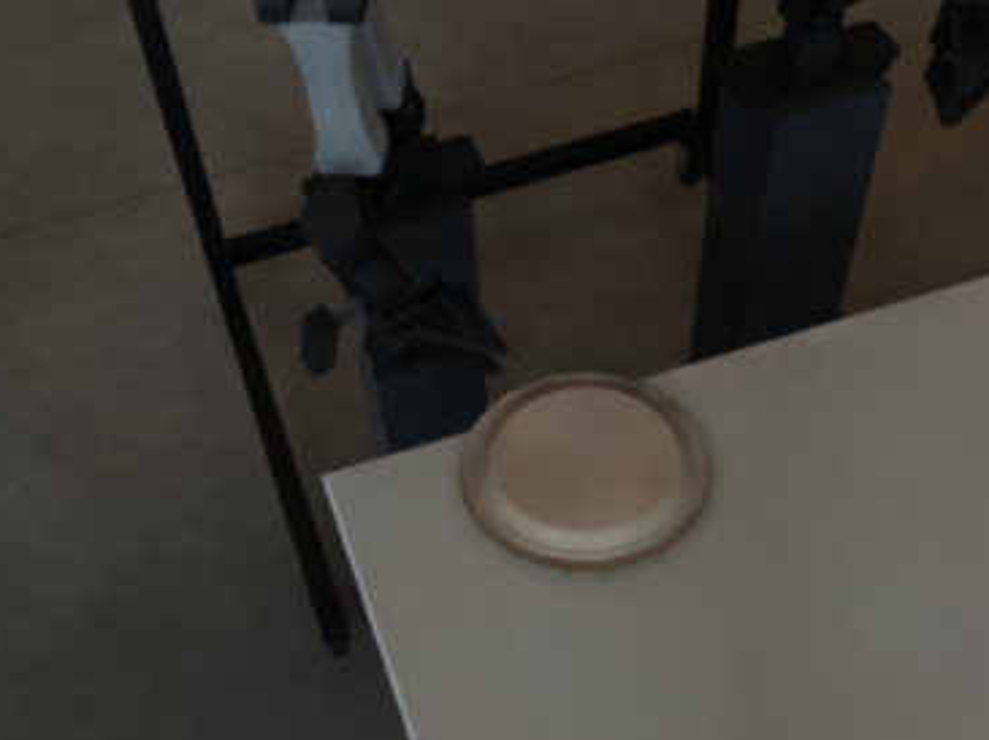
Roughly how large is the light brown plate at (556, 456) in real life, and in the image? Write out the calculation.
True size ≈ 23.0 cm
Opposite edges: (457, 470), (711, 470)
Size in the image = 711 − 457 = 254 px
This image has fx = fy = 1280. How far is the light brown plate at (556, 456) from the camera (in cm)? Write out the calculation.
Distance from the camera = focal length × true size ÷ size in the image = 1280 × 23.0 ÷ 254 = 115.9 cm
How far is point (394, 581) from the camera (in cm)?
112.5
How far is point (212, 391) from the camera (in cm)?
231.0
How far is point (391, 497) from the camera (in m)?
1.179
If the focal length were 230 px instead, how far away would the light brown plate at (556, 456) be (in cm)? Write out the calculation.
Distance from the camera = focal length × true size ÷ size in the image = 230 × 23.0 ÷ 254 = 20.8 cm
